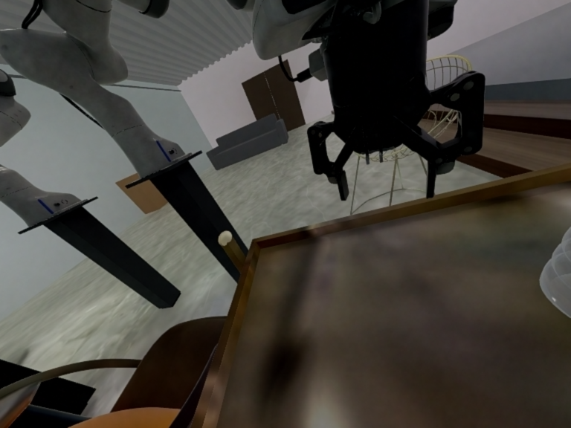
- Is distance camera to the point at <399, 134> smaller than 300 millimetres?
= Yes.
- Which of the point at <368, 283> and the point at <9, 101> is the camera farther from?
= point at <9, 101>
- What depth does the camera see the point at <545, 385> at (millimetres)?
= 94
